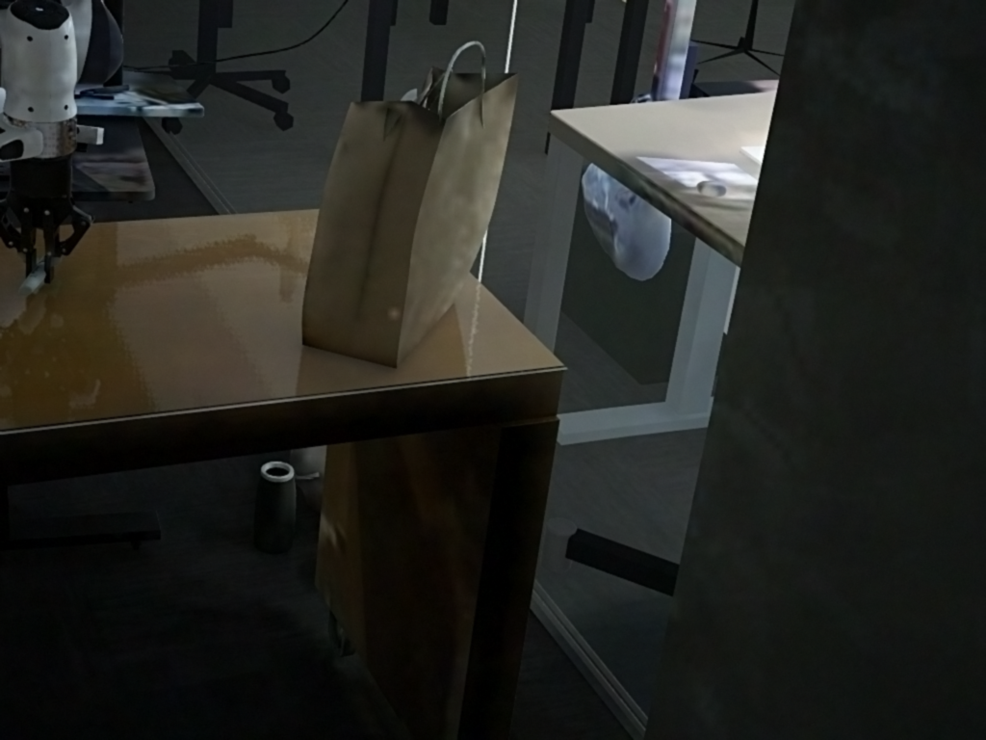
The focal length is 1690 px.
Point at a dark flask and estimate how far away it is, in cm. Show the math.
Location: (268, 526)
Edge pixels: (274, 461), (274, 554)
Apparent size = 554 - 461 = 93 px
Real size ≈ 17.4 cm
Distance = focal length × real size / apparent size = 1690 × 17.4 / 93 = 316.2 cm
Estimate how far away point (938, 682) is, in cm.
195.1
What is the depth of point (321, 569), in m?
2.85
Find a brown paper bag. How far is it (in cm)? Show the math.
Location: (450, 146)
Edge pixels: (368, 361), (441, 69)
Apparent size = √((441 - 368)² + (361 - 69)²) = 301 px
Real size ≈ 37.2 cm
Distance = focal length × real size / apparent size = 1690 × 37.2 / 301 = 208.9 cm
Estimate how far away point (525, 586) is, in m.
2.32
